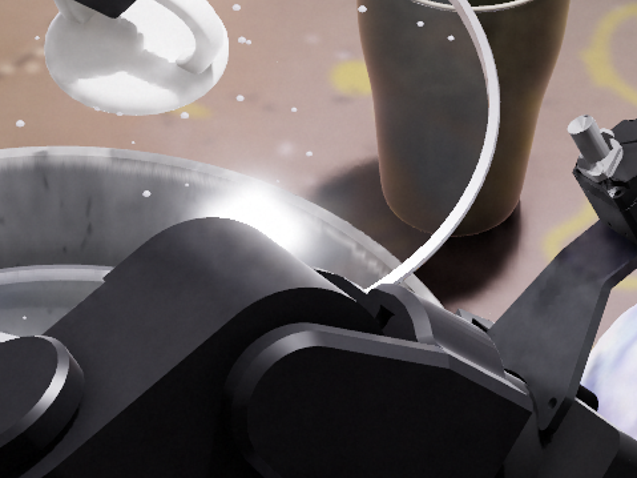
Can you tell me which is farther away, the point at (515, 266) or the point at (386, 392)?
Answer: The point at (515, 266) is further.
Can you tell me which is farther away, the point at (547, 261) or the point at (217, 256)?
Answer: The point at (547, 261) is further.
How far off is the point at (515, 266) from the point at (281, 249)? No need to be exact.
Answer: Close to 16 inches.
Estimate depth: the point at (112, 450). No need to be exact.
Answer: Approximately 40 inches.
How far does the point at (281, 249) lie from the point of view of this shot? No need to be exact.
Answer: Its depth is about 42 inches.
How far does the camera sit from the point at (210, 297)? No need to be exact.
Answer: 41 inches.
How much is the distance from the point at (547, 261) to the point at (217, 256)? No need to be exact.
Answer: About 16 inches.
